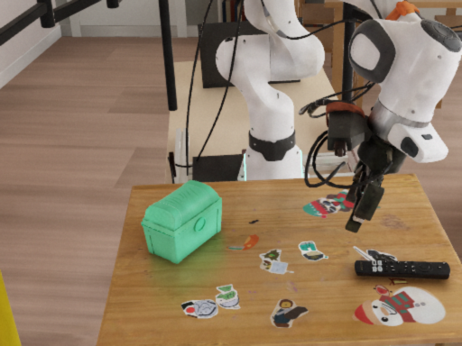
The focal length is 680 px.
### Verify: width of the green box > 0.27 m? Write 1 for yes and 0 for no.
0

